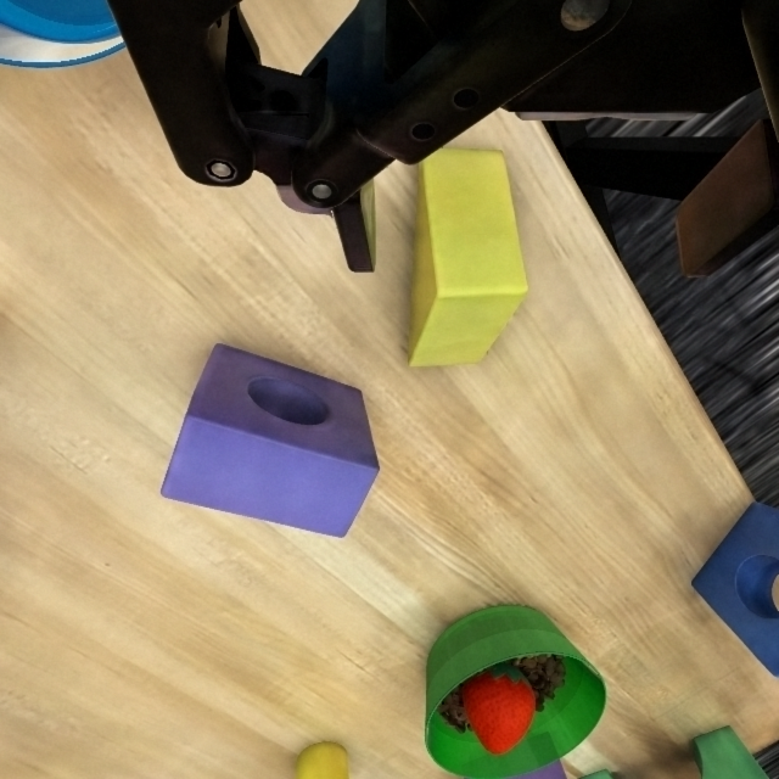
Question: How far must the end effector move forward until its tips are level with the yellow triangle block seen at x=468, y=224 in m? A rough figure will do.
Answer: 0.05 meters

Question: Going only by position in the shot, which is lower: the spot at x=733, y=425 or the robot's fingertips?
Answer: The spot at x=733, y=425

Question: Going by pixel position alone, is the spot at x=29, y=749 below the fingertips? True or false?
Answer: True

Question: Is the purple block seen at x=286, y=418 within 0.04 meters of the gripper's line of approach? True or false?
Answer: False

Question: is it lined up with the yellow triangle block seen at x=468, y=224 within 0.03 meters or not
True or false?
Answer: False

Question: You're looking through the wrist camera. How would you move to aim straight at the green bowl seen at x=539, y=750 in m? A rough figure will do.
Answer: 0.06 meters to the right, 0.23 meters down

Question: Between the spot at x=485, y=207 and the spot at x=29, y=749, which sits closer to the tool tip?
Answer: The spot at x=485, y=207

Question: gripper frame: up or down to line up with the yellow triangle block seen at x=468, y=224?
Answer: Up

